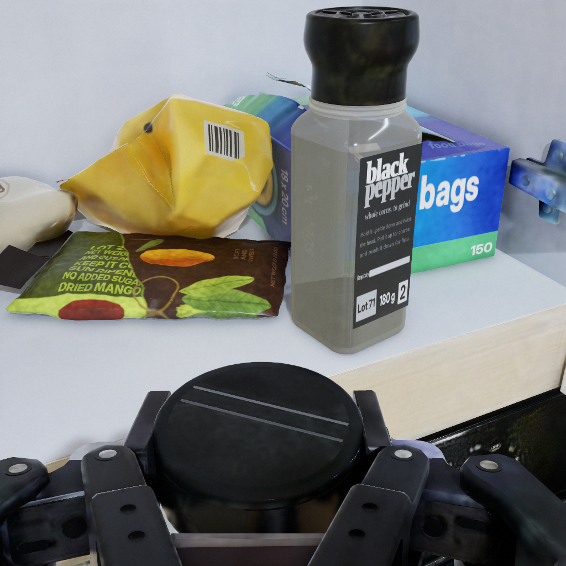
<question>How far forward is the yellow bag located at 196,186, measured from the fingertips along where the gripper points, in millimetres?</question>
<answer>around 241 mm</answer>
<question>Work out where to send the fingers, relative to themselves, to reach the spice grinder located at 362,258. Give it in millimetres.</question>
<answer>47 mm right, 19 mm up and 147 mm forward</answer>
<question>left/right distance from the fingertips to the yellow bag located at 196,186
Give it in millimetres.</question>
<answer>48 mm left</answer>
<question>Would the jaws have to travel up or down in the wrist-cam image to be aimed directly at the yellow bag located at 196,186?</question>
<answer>up</answer>
